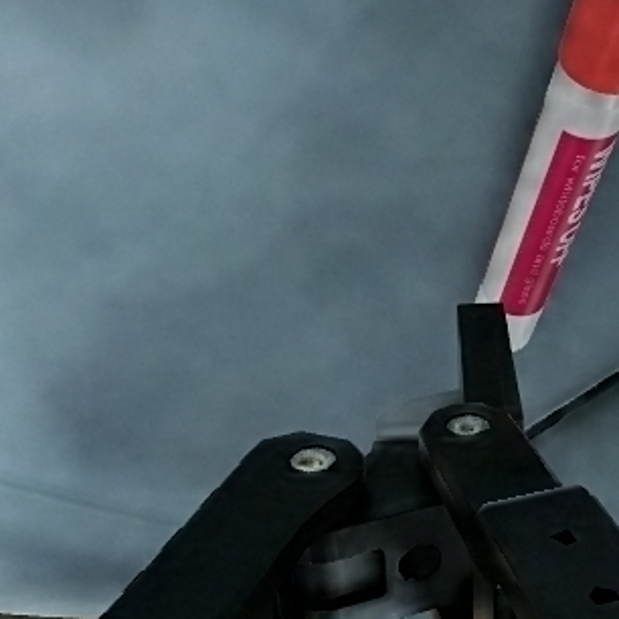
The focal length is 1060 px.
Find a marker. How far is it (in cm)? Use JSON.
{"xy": [528, 255], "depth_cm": 24.5}
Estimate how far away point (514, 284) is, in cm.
25.4
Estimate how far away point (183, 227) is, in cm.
25.2
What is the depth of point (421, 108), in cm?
22.5
